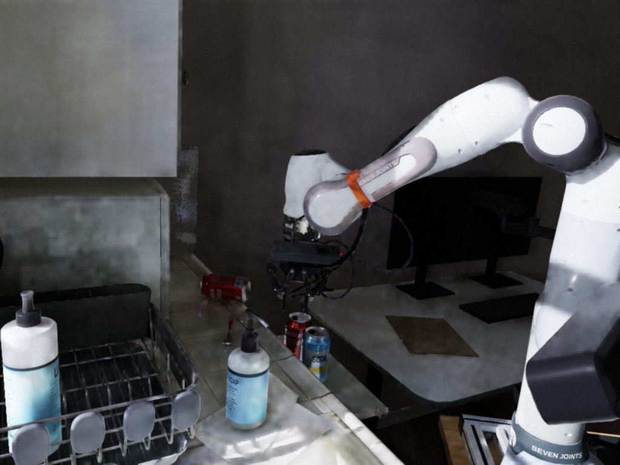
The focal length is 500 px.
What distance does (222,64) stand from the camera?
1595 millimetres

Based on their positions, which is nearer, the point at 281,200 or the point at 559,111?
the point at 559,111

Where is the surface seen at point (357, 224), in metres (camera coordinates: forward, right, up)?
(2.013, 0.192, 0.033)

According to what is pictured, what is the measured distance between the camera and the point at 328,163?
97.8 cm

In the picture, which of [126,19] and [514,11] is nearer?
[126,19]

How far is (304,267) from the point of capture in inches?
40.39

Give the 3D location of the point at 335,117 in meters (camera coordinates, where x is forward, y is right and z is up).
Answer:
(1.841, 0.093, 0.425)

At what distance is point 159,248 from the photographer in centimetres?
108.4

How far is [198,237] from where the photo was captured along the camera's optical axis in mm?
1702

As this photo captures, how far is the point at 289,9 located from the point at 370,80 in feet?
1.332

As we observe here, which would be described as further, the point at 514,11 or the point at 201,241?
the point at 514,11

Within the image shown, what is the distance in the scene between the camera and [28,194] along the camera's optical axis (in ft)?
3.133

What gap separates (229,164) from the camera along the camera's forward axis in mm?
1690

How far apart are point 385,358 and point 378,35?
1157 mm

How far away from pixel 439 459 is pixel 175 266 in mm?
1445

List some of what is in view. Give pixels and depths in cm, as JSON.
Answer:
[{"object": "red soda can", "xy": [227, 286], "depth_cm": 130.0}]

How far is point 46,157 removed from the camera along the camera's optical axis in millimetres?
861

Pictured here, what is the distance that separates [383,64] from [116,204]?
1238 mm
